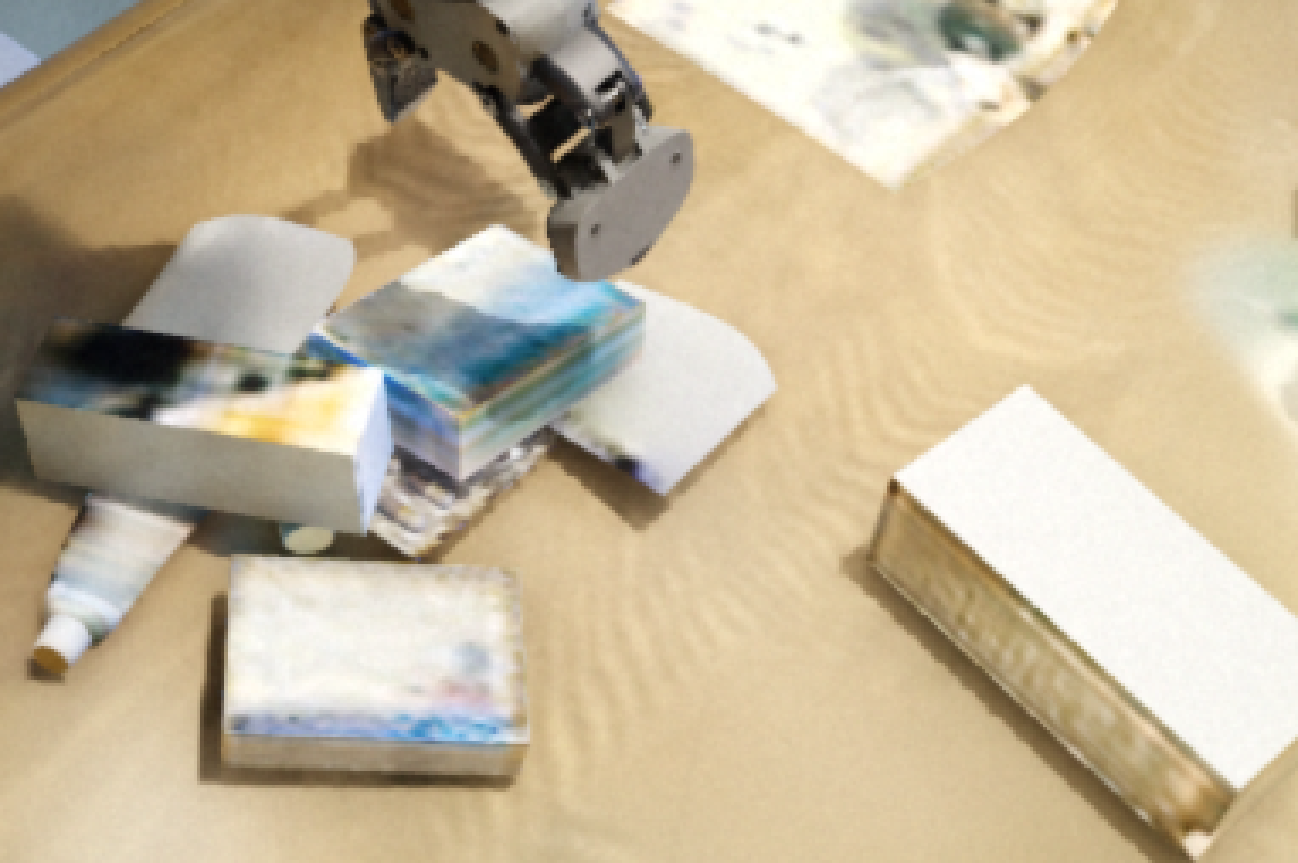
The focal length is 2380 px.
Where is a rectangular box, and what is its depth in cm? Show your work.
Location: (317, 463)
Endpoints: (17, 390), (390, 455)
Span in pixels = sqrt((390 - 17)^2 + (455 - 390)^2) = 379 px
Physical span ≈ 12.8 cm
Distance = focal length * physical span / span in pixels = 2380 * 12.8 / 379 = 80.4 cm
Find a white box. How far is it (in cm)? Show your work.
Location: (1112, 582)
Endpoints: (934, 449), (1285, 777)
Span in pixels = sqrt((1285 - 934)^2 + (777 - 449)^2) = 480 px
Physical span ≈ 16.7 cm
Distance = focal length * physical span / span in pixels = 2380 * 16.7 / 480 = 82.8 cm
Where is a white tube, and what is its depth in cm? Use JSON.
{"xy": [110, 569], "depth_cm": 81.3}
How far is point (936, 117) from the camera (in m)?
1.044
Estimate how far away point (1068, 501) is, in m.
0.854
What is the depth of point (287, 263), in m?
0.889
